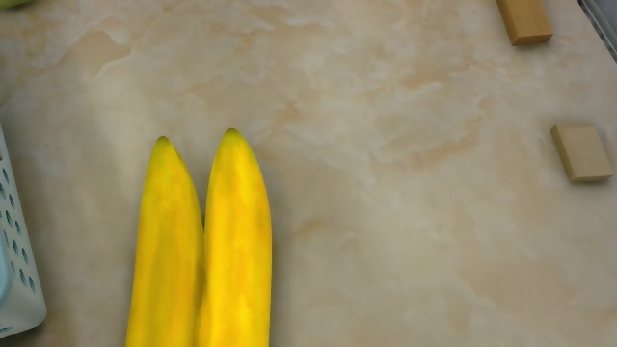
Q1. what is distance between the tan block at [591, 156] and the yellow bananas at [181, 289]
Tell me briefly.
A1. About 10.3 in, straight-line.

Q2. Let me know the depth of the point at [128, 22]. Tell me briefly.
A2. Somewhere near 15.2 in.

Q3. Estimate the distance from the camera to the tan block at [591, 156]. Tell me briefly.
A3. I'd say 15.0 in.

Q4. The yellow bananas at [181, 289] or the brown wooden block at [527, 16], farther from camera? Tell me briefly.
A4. The brown wooden block.

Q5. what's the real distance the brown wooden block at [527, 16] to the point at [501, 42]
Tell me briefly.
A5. Roughly 0.9 in.

